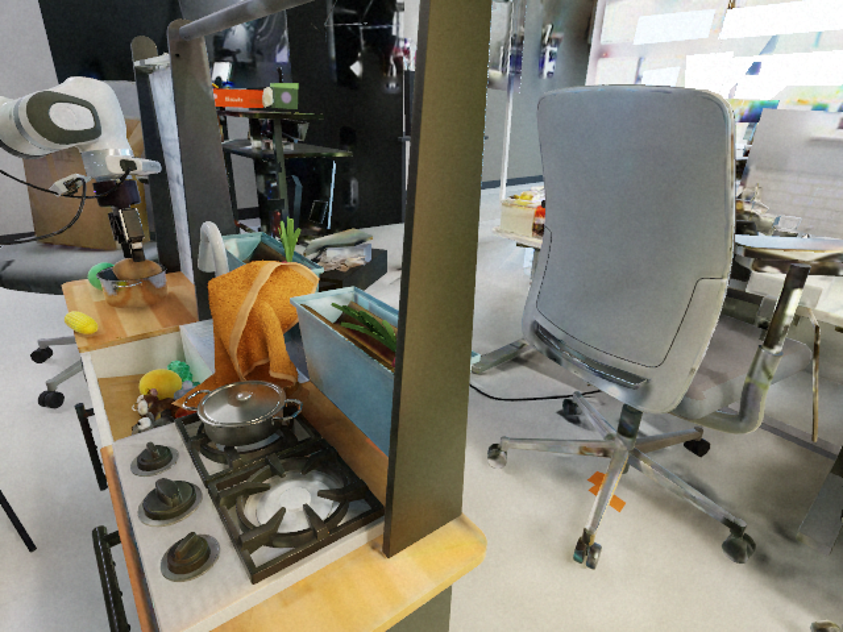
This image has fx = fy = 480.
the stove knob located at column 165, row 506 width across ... 2.0 in
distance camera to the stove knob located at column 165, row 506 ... 19.0 in
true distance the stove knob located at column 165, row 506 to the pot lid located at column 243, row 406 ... 5.0 in
